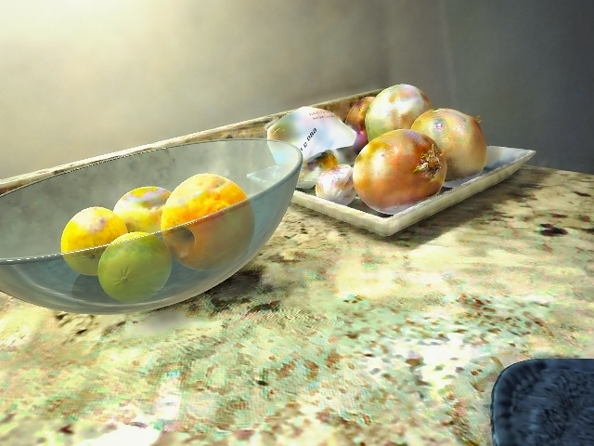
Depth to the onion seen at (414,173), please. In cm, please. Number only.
40.7
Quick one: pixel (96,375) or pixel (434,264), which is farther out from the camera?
pixel (434,264)
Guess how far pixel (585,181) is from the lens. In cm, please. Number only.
49.0
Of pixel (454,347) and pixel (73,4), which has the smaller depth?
pixel (454,347)
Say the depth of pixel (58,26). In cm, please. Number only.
45.3
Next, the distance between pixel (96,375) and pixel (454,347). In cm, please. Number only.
24.5
